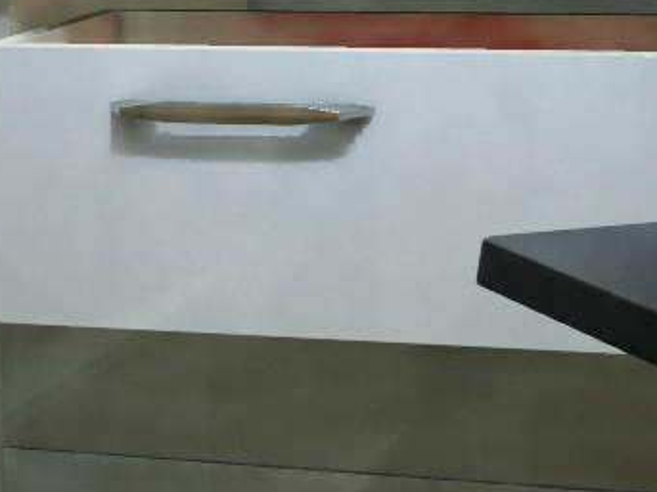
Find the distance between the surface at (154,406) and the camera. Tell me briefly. Close to 2.16 m.
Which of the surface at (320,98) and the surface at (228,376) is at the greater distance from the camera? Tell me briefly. That's the surface at (228,376).
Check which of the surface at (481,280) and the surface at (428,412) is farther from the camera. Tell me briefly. The surface at (428,412) is the farther one.
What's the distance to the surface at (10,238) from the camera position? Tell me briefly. The camera is 1.77 m from the surface at (10,238).
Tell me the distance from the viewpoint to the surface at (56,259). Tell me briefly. That's 1.77 m.
